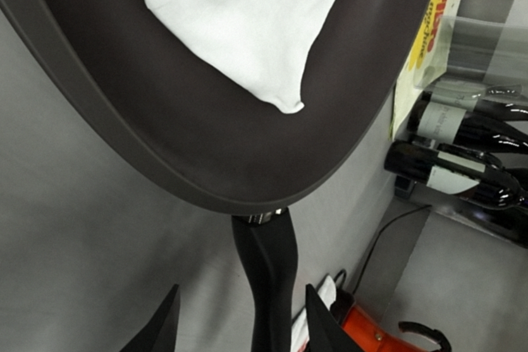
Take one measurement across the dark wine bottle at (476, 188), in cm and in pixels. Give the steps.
Real size ~ 7.2 cm
Edge pixels: (472, 202), (484, 165)
Size in the image = sqrt((484 - 472)**2 + (202 - 165)**2) = 39 px
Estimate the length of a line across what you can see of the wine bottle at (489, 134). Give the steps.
Real size ~ 7.1 cm
Edge pixels: (485, 152), (494, 117)
Size in the image = sqrt((494 - 485)**2 + (152 - 117)**2) = 36 px
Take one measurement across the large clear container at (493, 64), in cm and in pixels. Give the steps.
Real size ~ 12.0 cm
Edge pixels: (489, 100), (499, 23)
Size in the image = sqrt((499 - 489)**2 + (100 - 23)**2) = 78 px
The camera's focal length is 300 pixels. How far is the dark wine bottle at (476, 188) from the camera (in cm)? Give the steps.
Distance from the camera = focal length * real size / size in the image = 300 * 7.2 / 39 = 55.4 cm
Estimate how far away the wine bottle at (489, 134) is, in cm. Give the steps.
Distance from the camera = focal length * real size / size in the image = 300 * 7.1 / 36 = 59.2 cm
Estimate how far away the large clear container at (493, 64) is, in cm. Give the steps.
Distance from the camera = focal length * real size / size in the image = 300 * 12.0 / 78 = 46.2 cm
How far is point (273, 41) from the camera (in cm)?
16.3
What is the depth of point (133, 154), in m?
0.078
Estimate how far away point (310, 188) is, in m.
0.185
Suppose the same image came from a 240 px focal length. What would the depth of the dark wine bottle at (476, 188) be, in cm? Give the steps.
Distance from the camera = focal length * real size / size in the image = 240 * 7.2 / 39 = 44.3 cm
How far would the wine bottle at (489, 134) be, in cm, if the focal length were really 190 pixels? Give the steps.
Distance from the camera = focal length * real size / size in the image = 190 * 7.1 / 36 = 37.5 cm
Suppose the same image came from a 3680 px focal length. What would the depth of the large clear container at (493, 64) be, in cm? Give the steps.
Distance from the camera = focal length * real size / size in the image = 3680 * 12.0 / 78 = 566.2 cm
